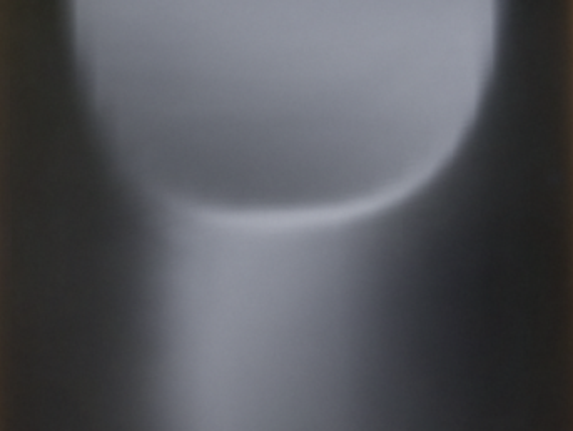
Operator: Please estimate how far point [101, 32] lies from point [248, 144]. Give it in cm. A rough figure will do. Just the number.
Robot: 1
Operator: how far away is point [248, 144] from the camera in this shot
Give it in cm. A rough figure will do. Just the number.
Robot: 8
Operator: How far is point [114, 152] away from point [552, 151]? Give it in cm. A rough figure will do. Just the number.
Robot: 3
